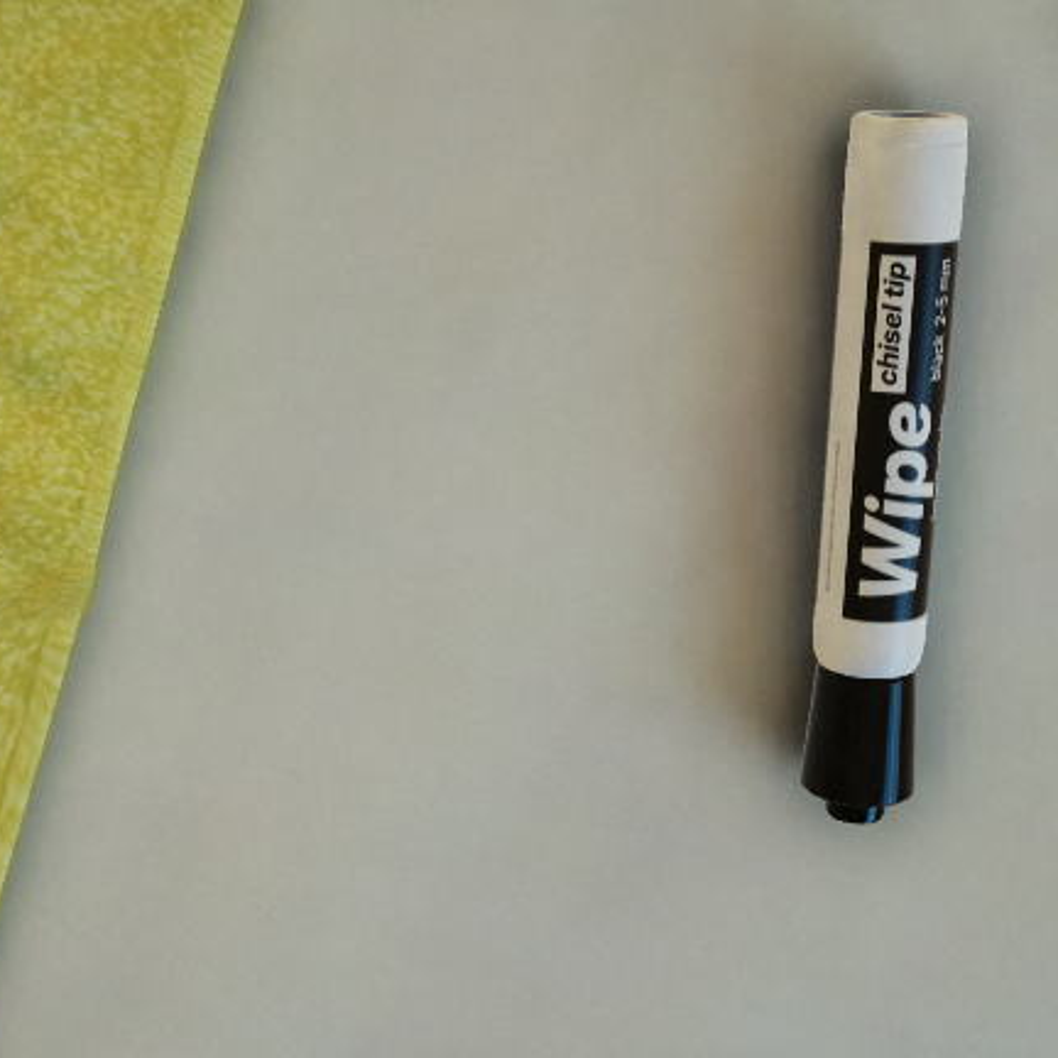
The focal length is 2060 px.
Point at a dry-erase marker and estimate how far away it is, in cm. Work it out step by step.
Position in the image: (902, 368)
Edge pixels: (863, 678), (910, 110)
Apparent span = sqrt((910 - 863)**2 + (678 - 110)**2) = 570 px
True span ~ 9.3 cm
Depth = focal length * true span / apparent span = 2060 * 9.3 / 570 = 33.6 cm
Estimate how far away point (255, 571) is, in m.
0.361
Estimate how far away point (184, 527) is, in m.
0.359
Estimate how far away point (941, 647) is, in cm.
36.4
